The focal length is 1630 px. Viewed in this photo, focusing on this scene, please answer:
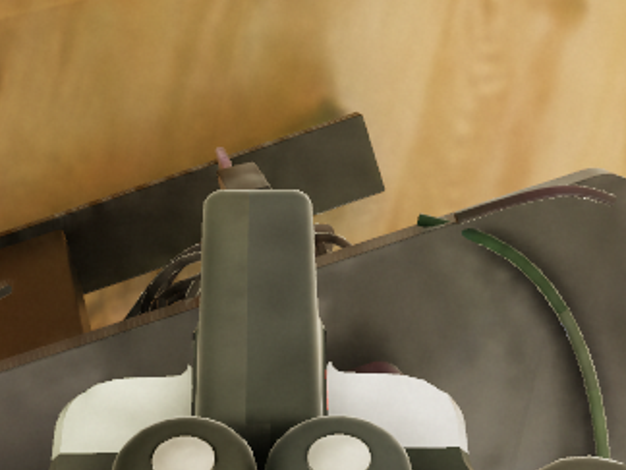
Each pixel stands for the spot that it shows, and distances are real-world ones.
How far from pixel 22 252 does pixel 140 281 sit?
16.5 cm

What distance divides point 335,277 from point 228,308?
1.731 ft

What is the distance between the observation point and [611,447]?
715mm

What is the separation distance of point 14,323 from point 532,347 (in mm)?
468

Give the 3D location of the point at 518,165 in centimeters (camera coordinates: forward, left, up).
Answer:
(147.7, -18.5, 6.3)

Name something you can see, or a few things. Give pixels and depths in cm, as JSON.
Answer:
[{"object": "cord", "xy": [603, 445], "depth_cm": 70.1}]

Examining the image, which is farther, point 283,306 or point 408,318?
point 408,318

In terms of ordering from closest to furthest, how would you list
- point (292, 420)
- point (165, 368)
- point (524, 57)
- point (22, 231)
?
point (292, 420), point (165, 368), point (22, 231), point (524, 57)

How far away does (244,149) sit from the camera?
1370mm

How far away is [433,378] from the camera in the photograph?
2.277 ft

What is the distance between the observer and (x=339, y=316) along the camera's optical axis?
68.1 centimetres

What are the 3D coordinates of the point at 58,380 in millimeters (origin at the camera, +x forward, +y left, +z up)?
(664, 104, -59)

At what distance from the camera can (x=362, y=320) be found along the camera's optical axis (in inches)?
26.91

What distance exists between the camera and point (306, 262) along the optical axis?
15.7cm

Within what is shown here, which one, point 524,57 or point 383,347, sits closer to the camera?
point 383,347

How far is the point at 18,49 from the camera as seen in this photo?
1.368 meters

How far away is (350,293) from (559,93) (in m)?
0.831

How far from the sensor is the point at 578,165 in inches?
58.58
